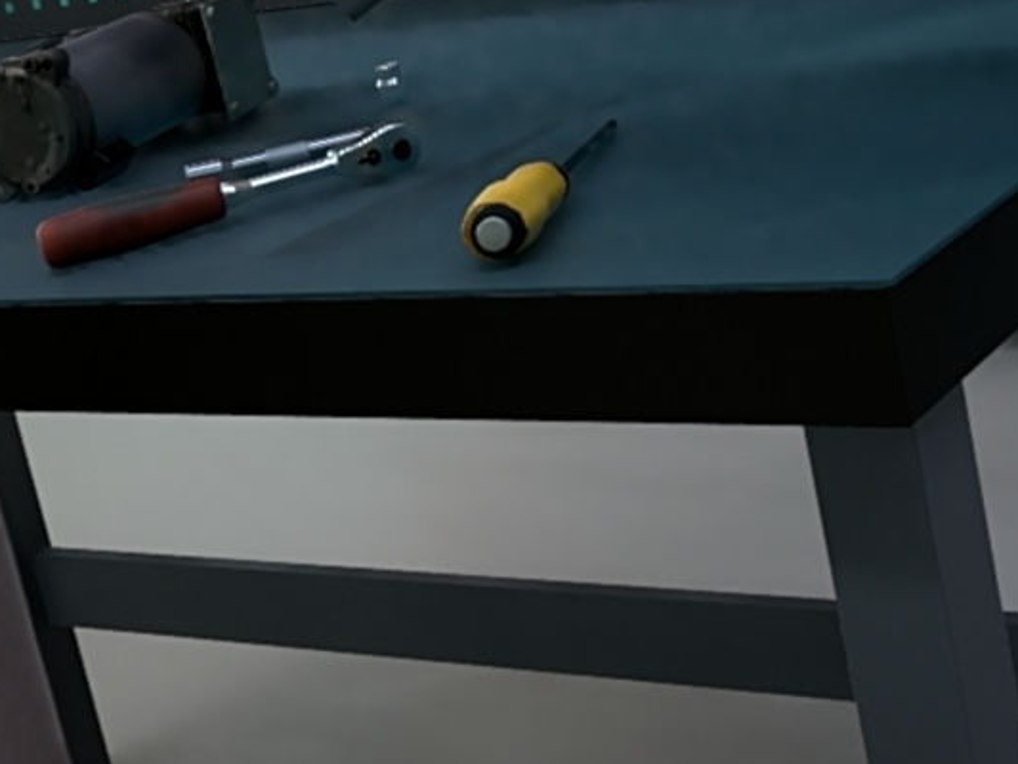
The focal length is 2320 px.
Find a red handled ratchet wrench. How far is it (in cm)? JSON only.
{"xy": [193, 207], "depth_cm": 116.1}
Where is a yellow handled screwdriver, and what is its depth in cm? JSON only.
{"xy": [505, 212], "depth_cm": 96.5}
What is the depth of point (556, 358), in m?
0.935
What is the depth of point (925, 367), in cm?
86.5
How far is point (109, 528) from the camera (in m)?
3.195
